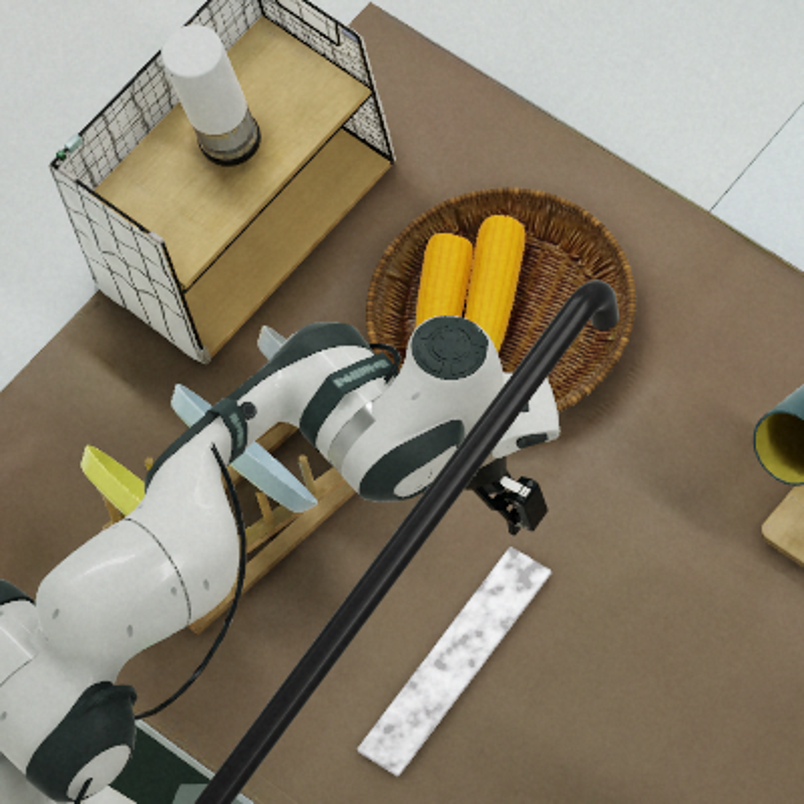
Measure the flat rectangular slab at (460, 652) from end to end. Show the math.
True size ≈ 26.7 cm
Edges: (377, 763), (532, 558)
Apparent size = √((532 - 377)² + (763 - 558)²) = 257 px
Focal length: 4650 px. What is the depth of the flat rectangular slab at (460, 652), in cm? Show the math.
Depth = focal length × true size / apparent size = 4650 × 26.7 / 257 = 483.1 cm
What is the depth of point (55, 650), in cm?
406.1
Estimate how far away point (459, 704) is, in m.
4.667
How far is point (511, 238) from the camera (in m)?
4.843
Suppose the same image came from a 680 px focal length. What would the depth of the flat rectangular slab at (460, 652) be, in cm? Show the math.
Depth = focal length × true size / apparent size = 680 × 26.7 / 257 = 70.6 cm
